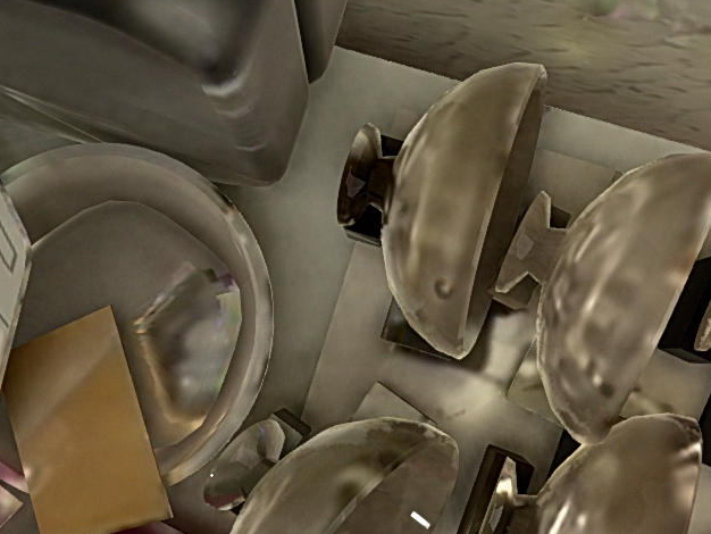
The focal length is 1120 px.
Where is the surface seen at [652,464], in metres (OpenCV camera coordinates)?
(0.086, 0.057, 0.333)

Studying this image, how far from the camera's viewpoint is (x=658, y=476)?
329 millimetres

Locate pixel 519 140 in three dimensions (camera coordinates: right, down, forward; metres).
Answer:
(0.059, -0.046, 0.407)

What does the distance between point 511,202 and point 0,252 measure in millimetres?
187

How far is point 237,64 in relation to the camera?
10.05 inches

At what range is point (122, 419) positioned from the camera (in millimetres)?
373

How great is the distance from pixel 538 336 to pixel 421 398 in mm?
77

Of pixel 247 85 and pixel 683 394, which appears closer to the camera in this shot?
pixel 247 85

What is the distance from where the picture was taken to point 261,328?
0.378 metres

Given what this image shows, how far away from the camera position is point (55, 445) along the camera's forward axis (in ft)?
1.227

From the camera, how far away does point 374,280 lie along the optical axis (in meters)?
0.432

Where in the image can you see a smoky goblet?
[343, 502]

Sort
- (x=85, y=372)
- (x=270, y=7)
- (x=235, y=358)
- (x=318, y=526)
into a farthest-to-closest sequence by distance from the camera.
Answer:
(x=235, y=358) > (x=85, y=372) > (x=318, y=526) > (x=270, y=7)

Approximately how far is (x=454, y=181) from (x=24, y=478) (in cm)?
17.8

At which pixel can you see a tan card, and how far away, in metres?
[73,448], 0.373 metres

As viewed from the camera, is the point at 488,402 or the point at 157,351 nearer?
the point at 157,351

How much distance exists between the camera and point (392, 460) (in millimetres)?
332

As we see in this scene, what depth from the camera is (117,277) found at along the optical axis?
383 mm

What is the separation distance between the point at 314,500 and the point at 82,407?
0.096 metres
